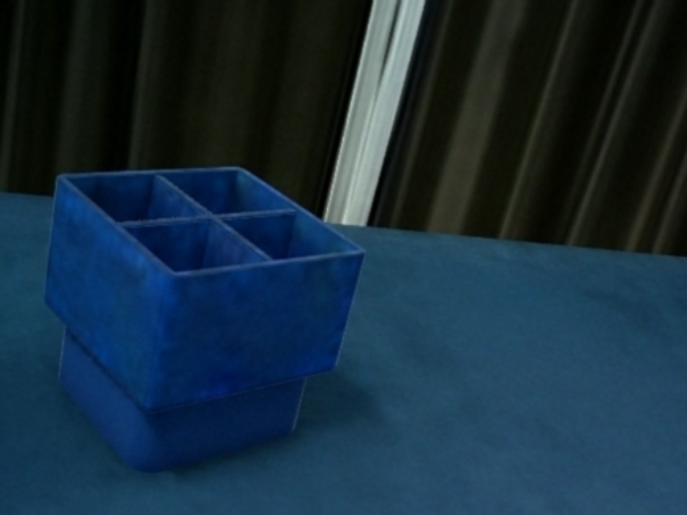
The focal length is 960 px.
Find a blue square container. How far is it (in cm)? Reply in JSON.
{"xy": [197, 362], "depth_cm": 24.7}
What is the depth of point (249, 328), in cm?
25.4
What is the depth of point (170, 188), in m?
0.280
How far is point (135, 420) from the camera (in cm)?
25.5
